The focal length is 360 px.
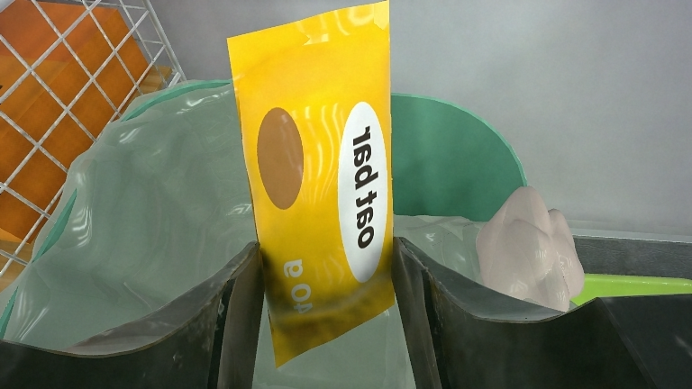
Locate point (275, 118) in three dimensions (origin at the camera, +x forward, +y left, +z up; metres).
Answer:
(0.118, 0.023, 0.025)

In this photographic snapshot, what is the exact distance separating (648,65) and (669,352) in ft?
1.110

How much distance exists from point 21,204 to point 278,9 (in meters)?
0.197

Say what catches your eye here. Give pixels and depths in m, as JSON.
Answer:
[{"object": "yellow snack packet", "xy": [316, 268], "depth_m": 0.126}, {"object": "wire shelf", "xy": [9, 269], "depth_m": 0.161}]

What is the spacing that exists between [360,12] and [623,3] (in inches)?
8.69

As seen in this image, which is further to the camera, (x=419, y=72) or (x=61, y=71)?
(x=419, y=72)

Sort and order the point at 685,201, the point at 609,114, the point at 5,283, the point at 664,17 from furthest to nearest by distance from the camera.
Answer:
1. the point at 685,201
2. the point at 609,114
3. the point at 664,17
4. the point at 5,283

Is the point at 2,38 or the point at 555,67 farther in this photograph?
the point at 555,67

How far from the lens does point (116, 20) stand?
0.649 feet

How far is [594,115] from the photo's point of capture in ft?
1.063

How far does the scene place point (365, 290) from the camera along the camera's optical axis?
0.139 meters

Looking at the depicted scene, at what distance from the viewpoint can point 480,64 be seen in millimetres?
287

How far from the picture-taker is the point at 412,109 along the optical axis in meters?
0.196

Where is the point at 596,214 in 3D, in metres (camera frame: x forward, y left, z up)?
(0.469, -0.329, -0.027)

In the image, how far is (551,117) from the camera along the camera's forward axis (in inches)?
12.98

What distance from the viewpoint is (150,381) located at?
0.207 feet

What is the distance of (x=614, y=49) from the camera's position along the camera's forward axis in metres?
0.267

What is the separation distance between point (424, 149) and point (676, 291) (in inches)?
12.43
